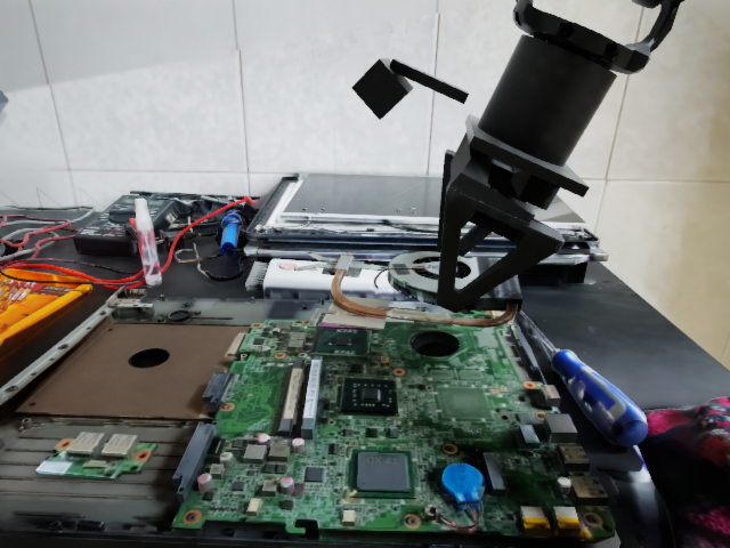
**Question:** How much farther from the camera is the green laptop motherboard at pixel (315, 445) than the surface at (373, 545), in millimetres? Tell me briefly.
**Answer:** Looks like 50 millimetres.

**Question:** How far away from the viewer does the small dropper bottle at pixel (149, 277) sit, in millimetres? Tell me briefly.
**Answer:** Roughly 476 millimetres.

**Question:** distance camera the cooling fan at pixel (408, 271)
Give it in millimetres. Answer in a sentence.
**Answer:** The depth is 340 millimetres.

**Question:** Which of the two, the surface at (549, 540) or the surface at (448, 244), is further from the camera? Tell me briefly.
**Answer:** The surface at (448, 244), I'd say.

